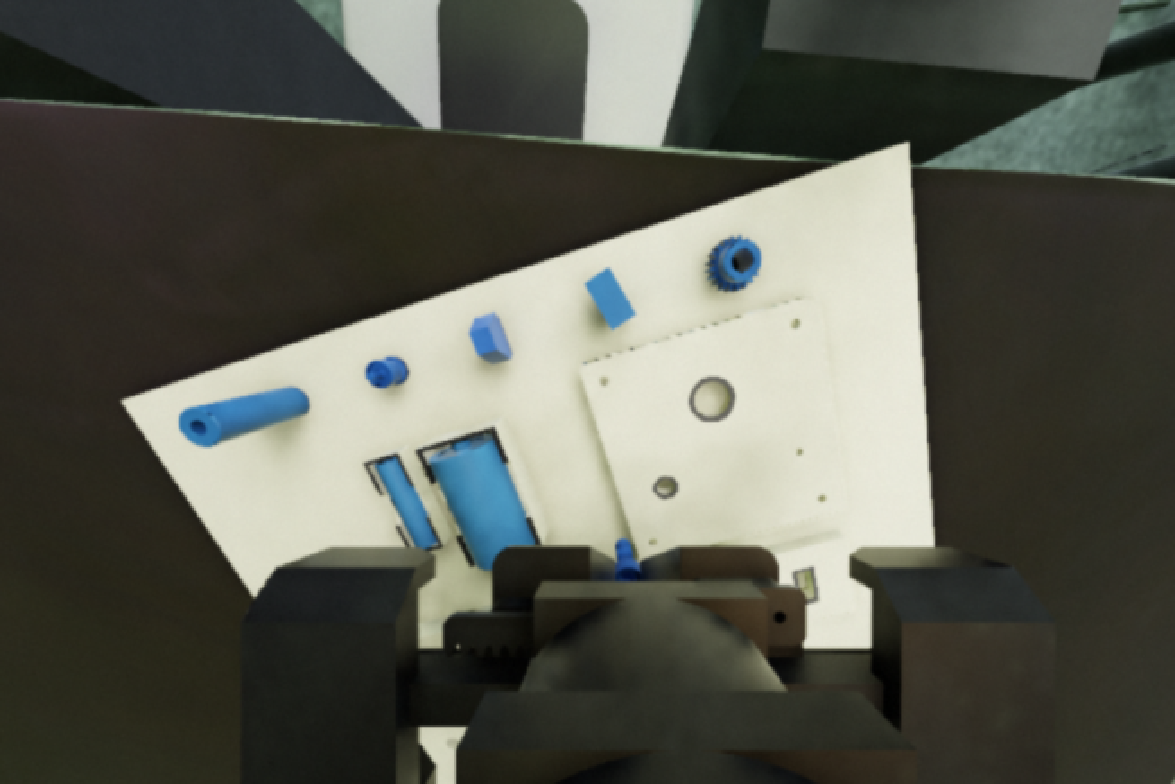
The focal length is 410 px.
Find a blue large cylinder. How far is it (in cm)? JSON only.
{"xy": [463, 470], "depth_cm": 17.9}
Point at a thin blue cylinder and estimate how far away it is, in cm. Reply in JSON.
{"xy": [411, 503], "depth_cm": 20.5}
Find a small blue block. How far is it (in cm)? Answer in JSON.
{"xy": [485, 339], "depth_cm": 16.7}
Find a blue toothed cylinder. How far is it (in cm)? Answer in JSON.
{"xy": [734, 280], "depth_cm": 16.7}
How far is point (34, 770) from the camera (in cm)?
29.1
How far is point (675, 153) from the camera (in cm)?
17.6
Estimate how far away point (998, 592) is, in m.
0.092
